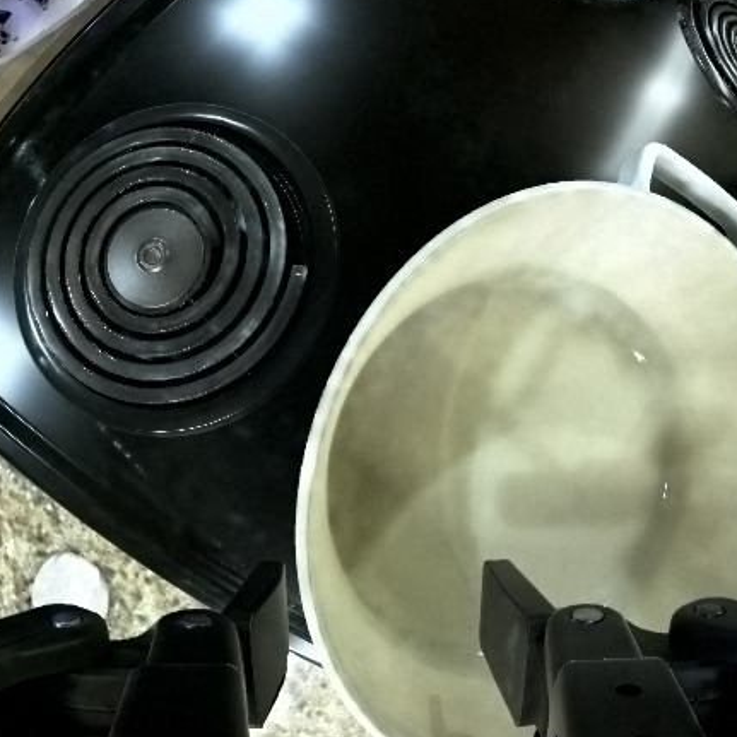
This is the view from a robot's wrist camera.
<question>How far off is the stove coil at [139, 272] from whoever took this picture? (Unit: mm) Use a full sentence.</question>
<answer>The distance from the camera to the stove coil at [139, 272] comes out to 239 millimeters.</answer>
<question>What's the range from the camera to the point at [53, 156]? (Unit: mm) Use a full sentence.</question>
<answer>Seen from the camera, the point at [53, 156] lies at a depth of 245 millimeters.</answer>
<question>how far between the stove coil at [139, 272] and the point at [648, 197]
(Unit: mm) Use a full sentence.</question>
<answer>Measured point to point, the stove coil at [139, 272] and the point at [648, 197] are 235 millimeters apart.</answer>
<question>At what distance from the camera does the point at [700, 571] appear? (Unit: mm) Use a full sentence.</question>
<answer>Measured from the camera, the point at [700, 571] is 229 millimeters away.</answer>
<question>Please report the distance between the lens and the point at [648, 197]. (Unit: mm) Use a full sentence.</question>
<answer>Relative to the camera, the point at [648, 197] sits at a depth of 169 millimeters.</answer>
